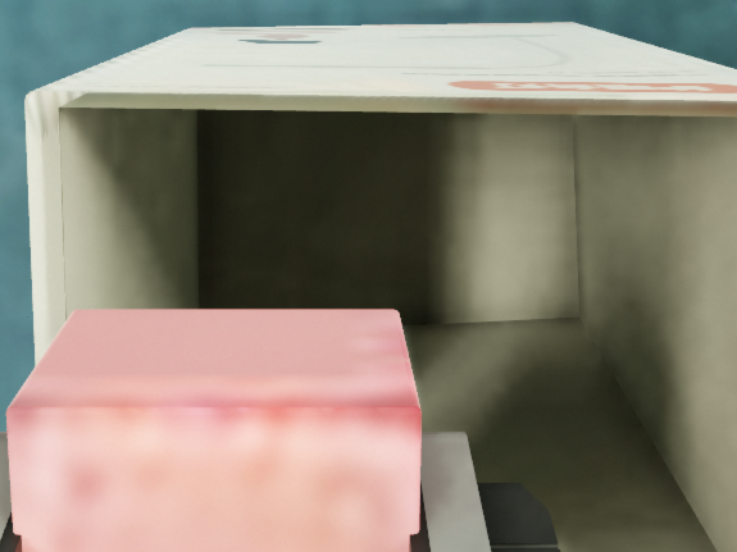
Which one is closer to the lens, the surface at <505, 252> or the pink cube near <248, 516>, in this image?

Looks like the pink cube near <248, 516>.

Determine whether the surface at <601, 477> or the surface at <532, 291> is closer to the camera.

The closer one is the surface at <601, 477>.

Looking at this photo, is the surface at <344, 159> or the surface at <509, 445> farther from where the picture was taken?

The surface at <344, 159> is deeper.

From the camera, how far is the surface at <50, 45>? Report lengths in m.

Roughly 0.373 m.

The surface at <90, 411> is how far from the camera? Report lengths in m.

Somewhere near 0.118 m.

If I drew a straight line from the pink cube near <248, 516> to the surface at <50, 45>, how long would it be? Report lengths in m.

~0.275 m

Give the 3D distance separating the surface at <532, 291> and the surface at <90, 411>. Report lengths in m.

Close to 0.275 m.

